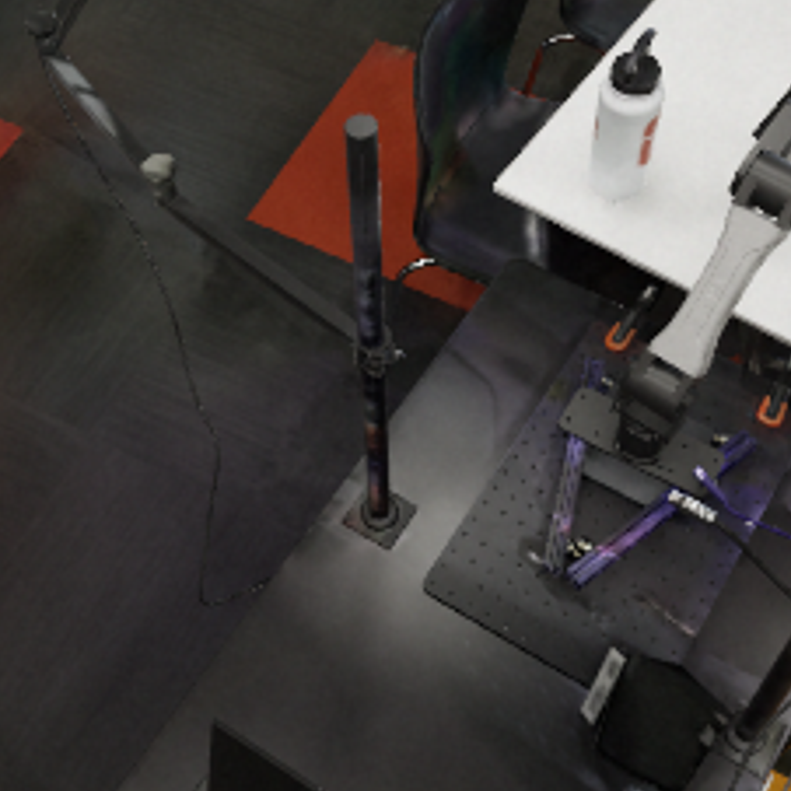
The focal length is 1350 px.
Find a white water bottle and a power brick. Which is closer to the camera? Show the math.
White water bottle: pixel (624, 127), depth ≈ 190.6 cm
Power brick: pixel (649, 698), depth ≈ 150.9 cm
Comparison: 150.9 < 190.6
Closer: power brick
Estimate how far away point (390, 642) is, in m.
1.62
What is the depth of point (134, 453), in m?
2.71
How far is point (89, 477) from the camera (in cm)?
268.5
